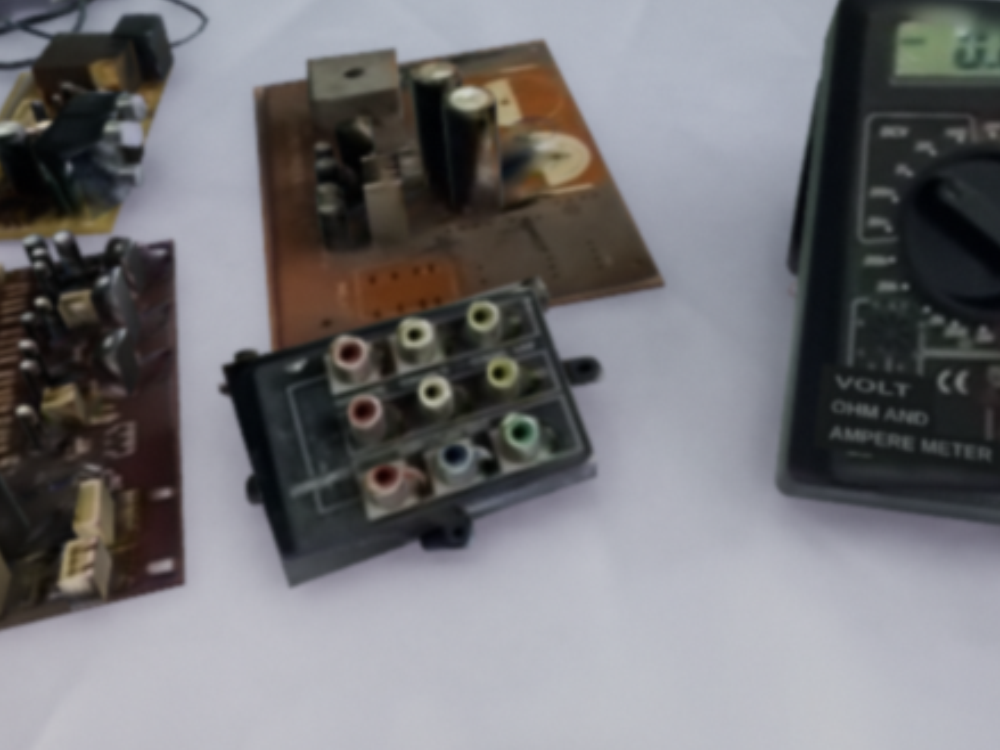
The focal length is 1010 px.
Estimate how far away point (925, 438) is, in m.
0.22
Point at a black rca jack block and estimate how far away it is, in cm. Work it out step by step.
Pixel: (481, 425)
Edges: (250, 475), (573, 394)
Apparent size = √((573 − 250)² + (475 − 394)²) = 333 px
Real size ≈ 7.6 cm
Depth = focal length × real size / apparent size = 1010 × 7.6 / 333 = 23.1 cm
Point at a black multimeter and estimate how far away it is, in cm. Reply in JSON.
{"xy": [900, 261], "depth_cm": 23.0}
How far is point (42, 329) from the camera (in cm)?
27.7
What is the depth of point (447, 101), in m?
0.30
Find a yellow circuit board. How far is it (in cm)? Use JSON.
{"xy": [85, 119], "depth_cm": 32.7}
